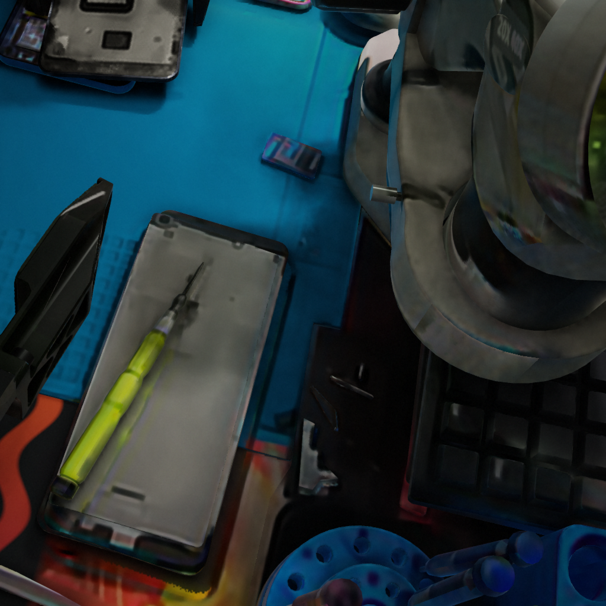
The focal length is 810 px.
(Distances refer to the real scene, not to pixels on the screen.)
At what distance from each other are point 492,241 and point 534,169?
8.0 centimetres

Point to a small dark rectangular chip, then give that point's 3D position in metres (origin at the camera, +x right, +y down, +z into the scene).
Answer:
(281, 152), at (-0.011, -0.081, 0.436)

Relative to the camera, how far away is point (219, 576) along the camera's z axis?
0.349 meters

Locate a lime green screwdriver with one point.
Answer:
(115,400)

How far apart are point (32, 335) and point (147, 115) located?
259 millimetres

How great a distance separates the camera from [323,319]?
15.86 inches

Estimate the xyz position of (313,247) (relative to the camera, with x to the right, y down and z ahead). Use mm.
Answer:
(6, -29, 419)

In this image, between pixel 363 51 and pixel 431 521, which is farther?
pixel 363 51

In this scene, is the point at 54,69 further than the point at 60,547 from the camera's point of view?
Yes

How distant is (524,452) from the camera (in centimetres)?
33.2

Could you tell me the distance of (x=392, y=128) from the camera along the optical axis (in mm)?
332

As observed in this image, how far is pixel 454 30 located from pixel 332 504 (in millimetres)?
209

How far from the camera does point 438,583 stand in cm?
26.5

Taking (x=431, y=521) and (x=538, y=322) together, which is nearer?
(x=538, y=322)

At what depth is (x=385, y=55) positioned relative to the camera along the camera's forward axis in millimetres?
452

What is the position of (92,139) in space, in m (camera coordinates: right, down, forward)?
(-0.112, -0.087, 0.428)

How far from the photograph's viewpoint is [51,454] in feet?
1.184

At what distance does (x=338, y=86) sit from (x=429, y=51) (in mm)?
149

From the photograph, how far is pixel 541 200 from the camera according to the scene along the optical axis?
18.6cm
